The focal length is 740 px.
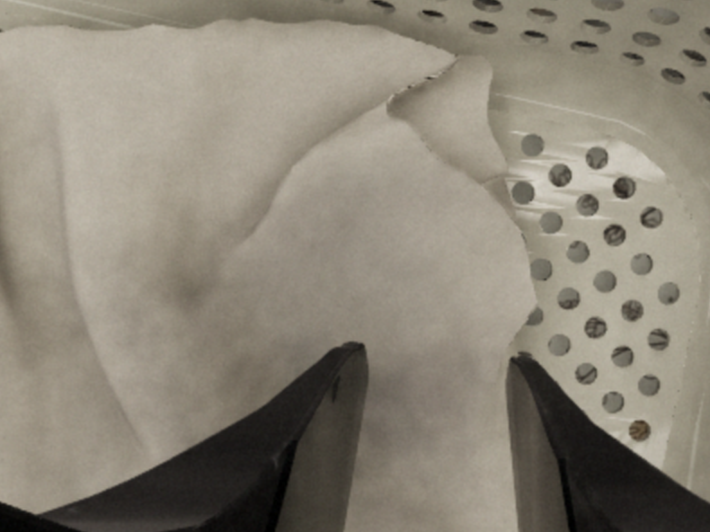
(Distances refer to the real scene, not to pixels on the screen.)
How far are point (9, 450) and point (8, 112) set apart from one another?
3.38 inches

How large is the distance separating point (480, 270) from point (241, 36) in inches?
3.27

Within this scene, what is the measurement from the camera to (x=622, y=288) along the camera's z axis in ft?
0.640

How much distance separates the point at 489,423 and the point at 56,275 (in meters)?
0.119

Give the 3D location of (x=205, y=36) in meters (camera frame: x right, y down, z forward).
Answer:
(-0.036, -0.056, 0.188)

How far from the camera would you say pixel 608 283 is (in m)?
0.199

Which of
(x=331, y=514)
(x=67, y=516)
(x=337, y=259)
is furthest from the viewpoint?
(x=337, y=259)

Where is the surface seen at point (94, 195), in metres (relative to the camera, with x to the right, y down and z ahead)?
(-0.063, -0.017, 0.188)

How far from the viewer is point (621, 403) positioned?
200mm

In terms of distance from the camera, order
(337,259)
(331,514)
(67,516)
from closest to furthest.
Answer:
(67,516) → (331,514) → (337,259)

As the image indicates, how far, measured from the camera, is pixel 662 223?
0.634 feet

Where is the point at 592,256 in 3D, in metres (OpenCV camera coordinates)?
(0.065, -0.003, 0.195)

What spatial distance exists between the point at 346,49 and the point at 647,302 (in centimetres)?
10.5

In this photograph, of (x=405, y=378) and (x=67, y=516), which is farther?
(x=405, y=378)

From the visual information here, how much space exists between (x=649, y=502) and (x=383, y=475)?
127 millimetres

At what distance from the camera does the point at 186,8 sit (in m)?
0.199

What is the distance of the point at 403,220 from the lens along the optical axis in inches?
7.09

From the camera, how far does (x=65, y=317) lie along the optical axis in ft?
0.664

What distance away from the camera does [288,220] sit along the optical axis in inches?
7.30

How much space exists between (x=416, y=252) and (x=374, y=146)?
0.028 metres

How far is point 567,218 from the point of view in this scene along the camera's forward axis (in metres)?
0.195

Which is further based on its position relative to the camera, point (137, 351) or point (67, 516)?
point (137, 351)

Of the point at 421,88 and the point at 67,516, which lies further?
the point at 421,88
